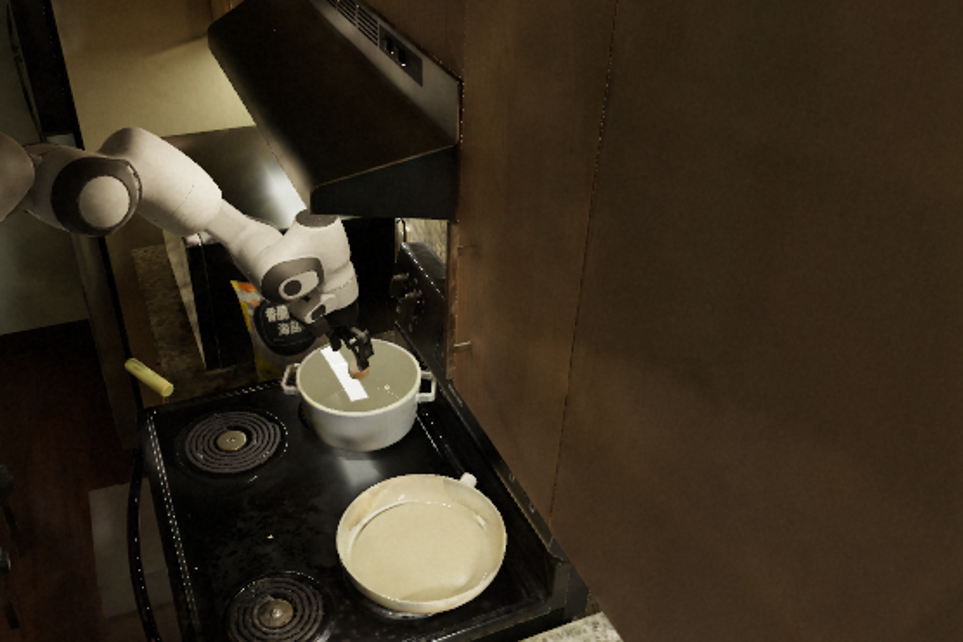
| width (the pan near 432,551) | 0.3 m |
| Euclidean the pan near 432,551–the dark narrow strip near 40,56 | 1.6 m |
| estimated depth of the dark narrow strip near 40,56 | 2.2 m |
